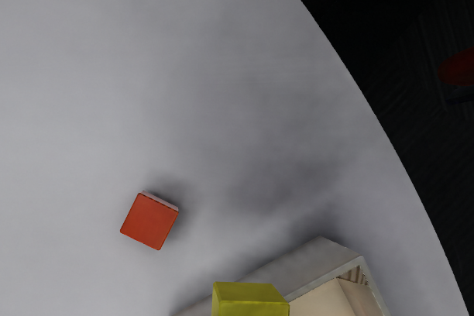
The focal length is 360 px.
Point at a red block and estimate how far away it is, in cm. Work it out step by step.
Pixel: (145, 228)
Opposite edges: (129, 210), (170, 230)
Size in pixels = √((170 − 129)² + (230 − 210)²) = 46 px
Actual size ≈ 3.0 cm
Distance from the camera = focal length × actual size ÷ size in pixels = 360 × 3.0 ÷ 46 = 23.5 cm
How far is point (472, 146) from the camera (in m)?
1.044
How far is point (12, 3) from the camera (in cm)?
24.3
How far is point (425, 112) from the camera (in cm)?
102.7
